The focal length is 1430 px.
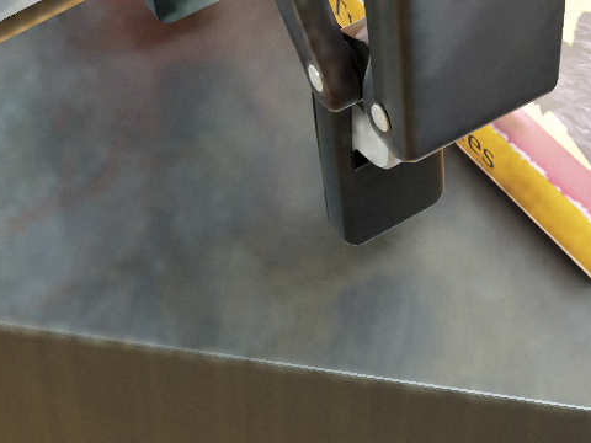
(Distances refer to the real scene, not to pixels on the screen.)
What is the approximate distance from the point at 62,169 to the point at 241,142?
0.036 meters

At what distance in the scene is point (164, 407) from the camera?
263mm

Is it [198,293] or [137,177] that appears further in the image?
[137,177]

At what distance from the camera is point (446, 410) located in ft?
0.814

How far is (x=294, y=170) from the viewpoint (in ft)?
0.921

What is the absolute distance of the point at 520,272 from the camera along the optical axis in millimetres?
263

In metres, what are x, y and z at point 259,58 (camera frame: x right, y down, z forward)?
(-0.008, -0.035, 0.304)

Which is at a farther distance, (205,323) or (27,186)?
(27,186)

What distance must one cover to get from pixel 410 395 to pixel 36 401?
72mm

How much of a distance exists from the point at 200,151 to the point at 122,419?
0.181 ft

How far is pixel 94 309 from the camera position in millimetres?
255

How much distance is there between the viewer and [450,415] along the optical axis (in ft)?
0.817

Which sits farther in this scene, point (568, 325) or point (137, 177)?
point (137, 177)

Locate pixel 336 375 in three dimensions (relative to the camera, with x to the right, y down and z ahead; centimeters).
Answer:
(0.7, 2.7, 24.7)

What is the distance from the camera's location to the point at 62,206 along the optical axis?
273 mm

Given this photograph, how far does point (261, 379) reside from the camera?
0.824ft

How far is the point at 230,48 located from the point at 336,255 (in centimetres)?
6.4

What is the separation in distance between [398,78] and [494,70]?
15mm

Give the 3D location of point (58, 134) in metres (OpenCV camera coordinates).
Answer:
(-0.048, -0.017, 0.287)

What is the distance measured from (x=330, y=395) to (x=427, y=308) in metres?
0.024

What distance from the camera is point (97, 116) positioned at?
0.291 meters
